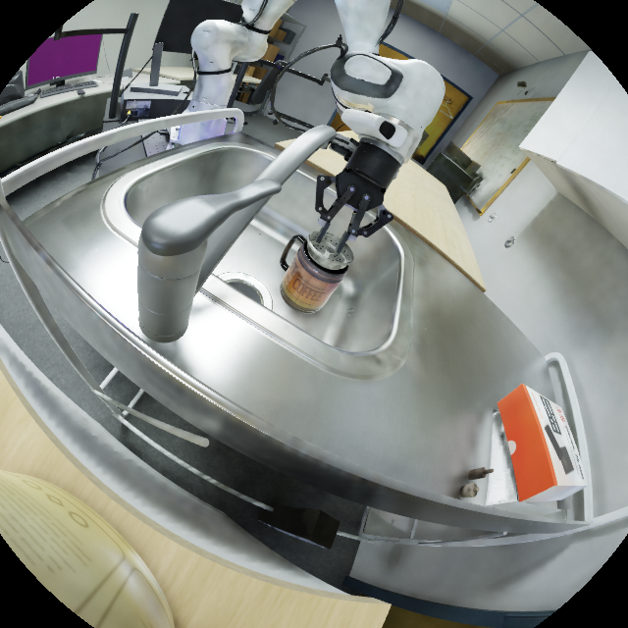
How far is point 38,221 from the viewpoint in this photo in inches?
6.77

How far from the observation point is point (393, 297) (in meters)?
0.378

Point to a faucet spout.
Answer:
(305,145)

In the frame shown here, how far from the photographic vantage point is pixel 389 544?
74.2 centimetres

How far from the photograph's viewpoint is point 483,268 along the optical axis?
1237 mm

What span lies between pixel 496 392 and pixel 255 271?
1.598 ft

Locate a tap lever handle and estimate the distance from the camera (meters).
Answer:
[201,212], 0.135 meters

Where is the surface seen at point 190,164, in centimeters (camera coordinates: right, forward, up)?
(-21.1, 36.8, 25.6)

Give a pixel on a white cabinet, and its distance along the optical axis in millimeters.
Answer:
[549,136], 558 millimeters

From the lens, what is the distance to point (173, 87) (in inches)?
28.86

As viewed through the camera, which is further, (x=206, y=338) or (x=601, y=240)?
(x=601, y=240)

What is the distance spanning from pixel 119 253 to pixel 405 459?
352mm

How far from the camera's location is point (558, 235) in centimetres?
74.7

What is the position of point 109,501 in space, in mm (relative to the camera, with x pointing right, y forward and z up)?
(-129, 100, -118)

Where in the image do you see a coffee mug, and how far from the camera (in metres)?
(316, 285), 0.414 metres

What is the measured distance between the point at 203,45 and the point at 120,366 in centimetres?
70.0

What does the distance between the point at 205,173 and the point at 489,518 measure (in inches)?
25.81

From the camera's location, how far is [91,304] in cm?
11.6

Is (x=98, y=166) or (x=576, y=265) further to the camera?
(x=576, y=265)

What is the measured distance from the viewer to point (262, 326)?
0.784 feet

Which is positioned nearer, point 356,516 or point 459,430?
point 459,430
